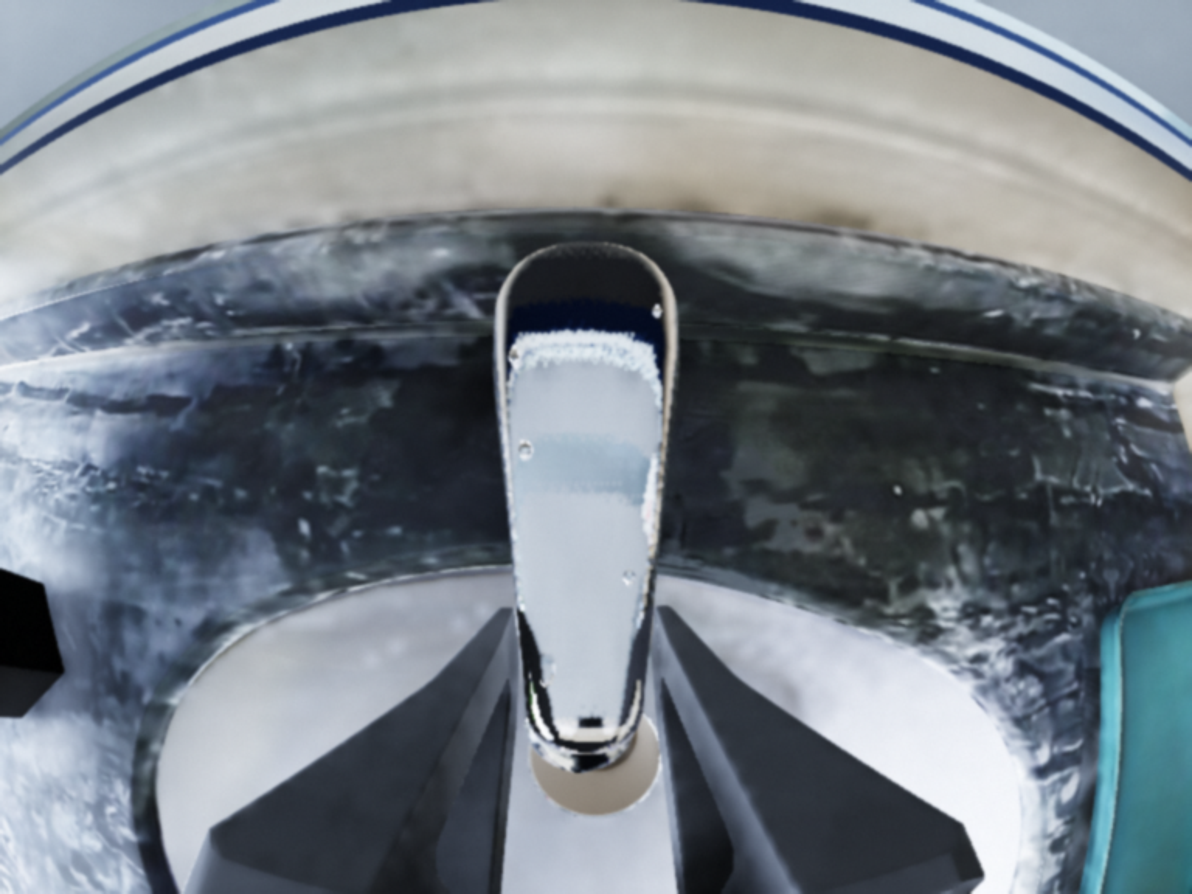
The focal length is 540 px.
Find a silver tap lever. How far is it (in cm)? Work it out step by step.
Pixel: (556, 331)
Endpoints: (505, 497), (663, 497)
Apparent span = 663 - 505 = 158 px
Real span ≈ 3.4 cm
Distance = focal length × real span / apparent span = 540 × 3.4 / 158 = 11.6 cm
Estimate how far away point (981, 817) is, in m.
0.208
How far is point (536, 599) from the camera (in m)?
0.102
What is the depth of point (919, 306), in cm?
23.3
